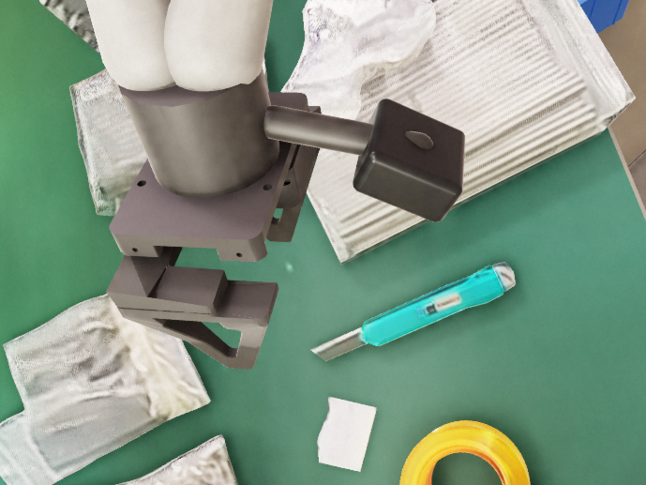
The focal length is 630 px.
| Euclidean distance the teal utility knife at pixel 402,323 to the spot at pixel 518,53 (centimetres) | 26.7 |
| the teal utility knife at pixel 402,323 distance from viewpoint (centimetres) | 56.5 |
| estimated depth of the bag at pixel 361,26 (centimetres) | 55.5 |
| the spot at pixel 93,324 vs the spot at pixel 192,95 closest | spot at pixel 192,95 |
| depth at the white paper scrap at pixel 356,423 (centimetres) | 57.2 |
| the spot at pixel 221,309 distance to camera (centimetres) | 26.0 |
| lens-to-spot at pixel 398,144 distance (centimetres) | 25.2 |
| measured distance the white paper scrap at pixel 356,423 to the bag at pixel 361,26 (centimetres) | 35.7 |
